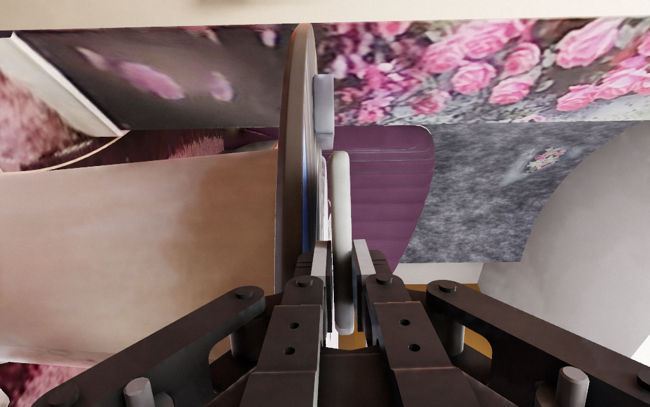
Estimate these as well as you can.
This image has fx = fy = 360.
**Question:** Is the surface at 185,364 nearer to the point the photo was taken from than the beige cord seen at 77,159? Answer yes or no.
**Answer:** Yes.

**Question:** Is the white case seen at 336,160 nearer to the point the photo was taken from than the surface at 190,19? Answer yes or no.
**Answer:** Yes.

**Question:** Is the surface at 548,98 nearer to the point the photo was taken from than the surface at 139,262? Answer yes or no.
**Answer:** No.

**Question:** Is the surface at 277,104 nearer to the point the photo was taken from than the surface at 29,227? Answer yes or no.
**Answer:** No.

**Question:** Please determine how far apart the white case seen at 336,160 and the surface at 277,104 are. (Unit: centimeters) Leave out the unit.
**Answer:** 59.1

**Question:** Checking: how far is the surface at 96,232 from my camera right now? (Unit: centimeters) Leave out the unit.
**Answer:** 28.8

